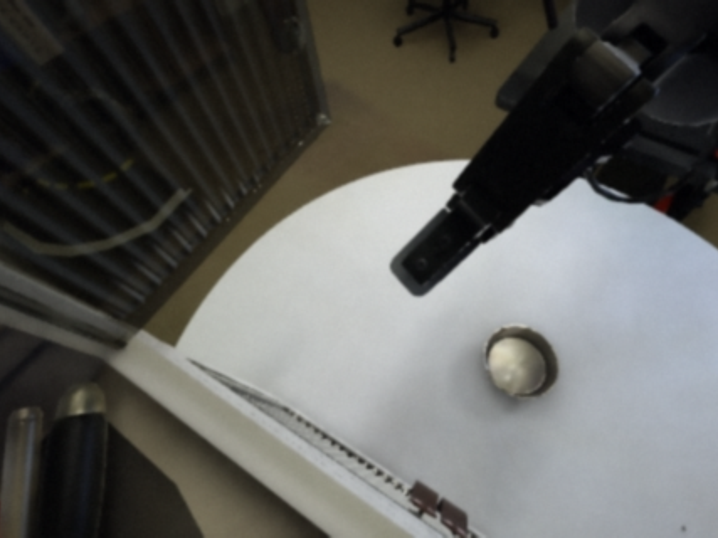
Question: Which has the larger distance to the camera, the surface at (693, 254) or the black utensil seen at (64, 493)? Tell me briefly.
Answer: My answer is the surface at (693, 254).

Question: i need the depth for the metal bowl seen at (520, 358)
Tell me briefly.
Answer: 0.456 m or so.

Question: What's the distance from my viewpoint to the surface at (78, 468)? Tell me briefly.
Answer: 0.165 m or so.

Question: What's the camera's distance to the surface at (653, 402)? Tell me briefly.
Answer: Roughly 0.412 m from the viewpoint.

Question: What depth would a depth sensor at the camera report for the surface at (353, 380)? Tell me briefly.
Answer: Somewhere near 0.473 m.

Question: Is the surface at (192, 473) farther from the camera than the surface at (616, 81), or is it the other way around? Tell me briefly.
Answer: The surface at (192, 473).

